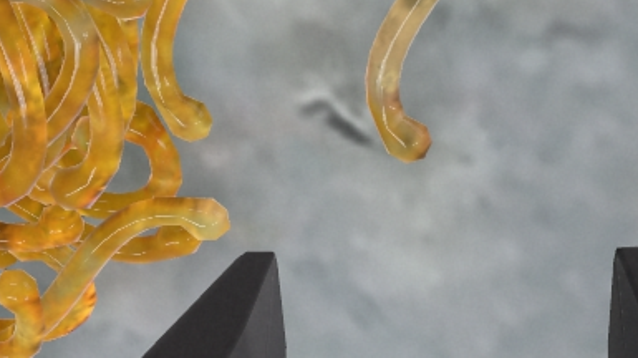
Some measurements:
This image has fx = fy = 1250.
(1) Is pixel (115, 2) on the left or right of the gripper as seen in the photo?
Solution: left
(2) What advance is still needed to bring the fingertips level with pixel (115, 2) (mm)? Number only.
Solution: 65
